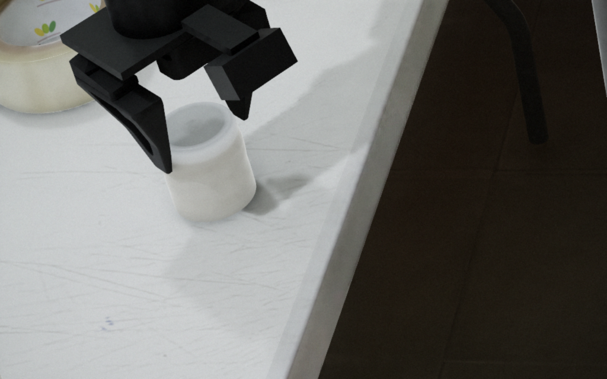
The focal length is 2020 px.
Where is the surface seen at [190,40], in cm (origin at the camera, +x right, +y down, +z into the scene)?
(-6.6, -8.6, 117.2)

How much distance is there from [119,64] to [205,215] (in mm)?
139

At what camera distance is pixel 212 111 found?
49.19 inches

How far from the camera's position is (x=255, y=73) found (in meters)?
1.118

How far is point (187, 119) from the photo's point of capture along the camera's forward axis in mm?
1249

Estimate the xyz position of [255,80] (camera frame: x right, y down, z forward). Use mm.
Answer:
(-26, -61, 1118)

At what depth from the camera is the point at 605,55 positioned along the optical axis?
3.118 ft

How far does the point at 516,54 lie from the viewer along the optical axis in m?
2.345

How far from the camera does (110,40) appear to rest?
117.6cm

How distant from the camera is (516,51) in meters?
2.342

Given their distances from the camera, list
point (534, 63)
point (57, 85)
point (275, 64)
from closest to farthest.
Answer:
point (275, 64) → point (57, 85) → point (534, 63)

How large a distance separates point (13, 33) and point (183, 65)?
29.4 cm

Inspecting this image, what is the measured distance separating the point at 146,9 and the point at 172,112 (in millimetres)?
117

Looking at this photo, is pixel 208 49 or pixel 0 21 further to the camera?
pixel 0 21

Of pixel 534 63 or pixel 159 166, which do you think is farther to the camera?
pixel 534 63

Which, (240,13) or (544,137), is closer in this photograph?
(240,13)

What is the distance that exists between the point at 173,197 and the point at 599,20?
399mm

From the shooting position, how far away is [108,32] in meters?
1.182

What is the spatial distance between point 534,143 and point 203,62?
4.226ft

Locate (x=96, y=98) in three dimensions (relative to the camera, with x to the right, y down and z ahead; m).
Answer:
(-0.123, -0.054, 1.206)

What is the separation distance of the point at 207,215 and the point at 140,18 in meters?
0.152

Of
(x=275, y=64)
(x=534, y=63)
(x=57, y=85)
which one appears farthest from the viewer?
(x=534, y=63)

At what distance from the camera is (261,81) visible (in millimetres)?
1120
